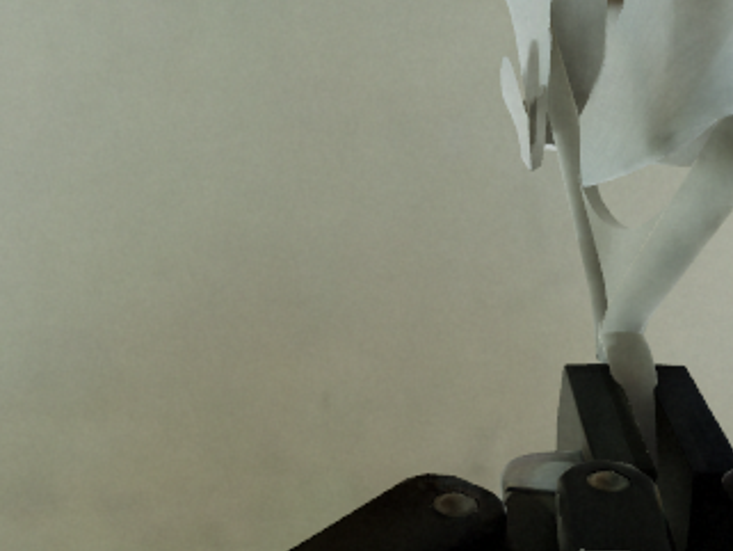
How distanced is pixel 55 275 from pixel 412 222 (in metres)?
0.61

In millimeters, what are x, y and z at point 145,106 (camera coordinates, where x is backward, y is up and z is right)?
(-1846, 281, -368)

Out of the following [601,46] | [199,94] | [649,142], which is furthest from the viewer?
[199,94]

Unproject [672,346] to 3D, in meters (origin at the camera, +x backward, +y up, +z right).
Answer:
(-1.954, -0.130, 0.564)

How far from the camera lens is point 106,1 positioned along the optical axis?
1.83m

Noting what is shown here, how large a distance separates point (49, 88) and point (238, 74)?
1.018 feet

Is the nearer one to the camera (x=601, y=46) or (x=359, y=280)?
(x=601, y=46)

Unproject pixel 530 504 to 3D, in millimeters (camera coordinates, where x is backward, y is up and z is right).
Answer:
(-130, -28, 20)

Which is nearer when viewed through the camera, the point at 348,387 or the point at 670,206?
the point at 670,206

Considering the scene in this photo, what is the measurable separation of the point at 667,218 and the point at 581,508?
3.8cm

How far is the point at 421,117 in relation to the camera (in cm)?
188.3

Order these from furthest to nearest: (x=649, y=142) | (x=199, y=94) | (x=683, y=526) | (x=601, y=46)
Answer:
(x=199, y=94)
(x=601, y=46)
(x=683, y=526)
(x=649, y=142)

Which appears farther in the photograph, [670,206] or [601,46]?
[601,46]

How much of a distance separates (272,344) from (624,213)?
0.67 metres

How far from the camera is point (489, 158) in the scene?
1.90 m

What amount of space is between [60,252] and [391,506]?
181.4 cm

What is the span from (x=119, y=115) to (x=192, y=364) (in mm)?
438

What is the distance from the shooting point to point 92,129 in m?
1.84

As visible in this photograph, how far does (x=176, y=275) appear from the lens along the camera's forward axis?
73.80 inches

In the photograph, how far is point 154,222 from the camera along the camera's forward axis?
6.115ft

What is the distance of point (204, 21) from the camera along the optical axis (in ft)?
6.04

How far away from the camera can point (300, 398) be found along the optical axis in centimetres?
191.0

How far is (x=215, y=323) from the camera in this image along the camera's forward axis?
74.29 inches
